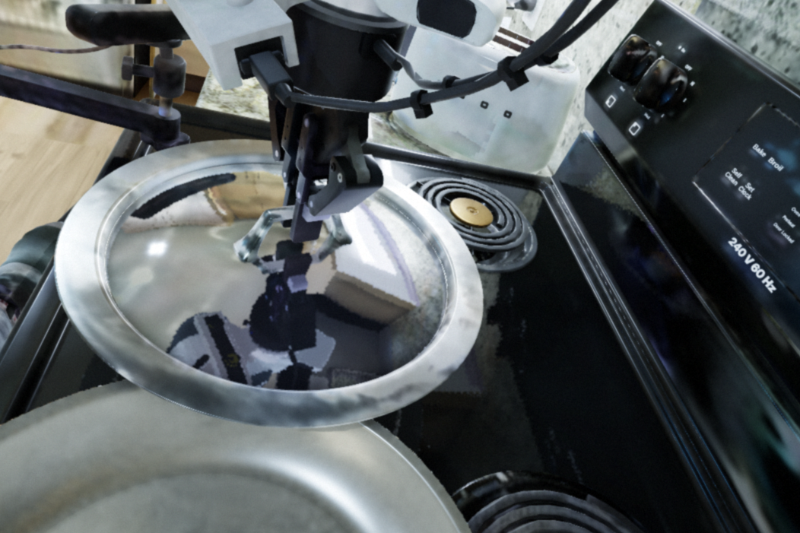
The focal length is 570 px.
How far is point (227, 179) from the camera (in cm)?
48.7
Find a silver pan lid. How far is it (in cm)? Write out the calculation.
Location: (164, 237)
Endpoints: (61, 227), (472, 345)
Size in the image = sqrt((472 - 61)^2 + (345 - 227)^2) = 428 px
Real size: about 29.7 cm
Depth = focal length * real size / size in the image = 570 * 29.7 / 428 = 39.6 cm
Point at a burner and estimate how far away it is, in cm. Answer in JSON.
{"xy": [473, 208], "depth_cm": 71.6}
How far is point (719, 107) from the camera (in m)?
0.567
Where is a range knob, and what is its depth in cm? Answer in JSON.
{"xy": [627, 62], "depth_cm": 68.0}
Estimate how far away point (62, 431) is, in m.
0.322
